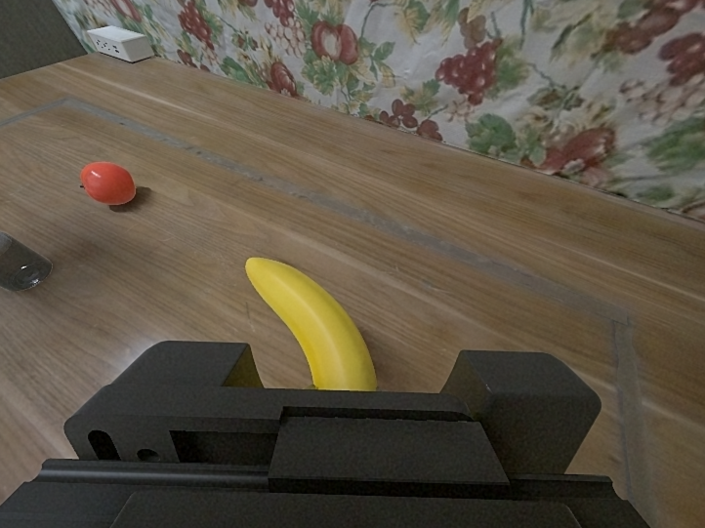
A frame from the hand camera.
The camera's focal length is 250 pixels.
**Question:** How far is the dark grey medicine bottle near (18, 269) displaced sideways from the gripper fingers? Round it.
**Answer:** 35 cm left or so.

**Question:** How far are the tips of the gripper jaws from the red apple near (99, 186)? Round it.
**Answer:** approx 40 cm

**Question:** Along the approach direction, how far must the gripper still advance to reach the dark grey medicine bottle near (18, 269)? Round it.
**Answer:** I'd say 13 cm.

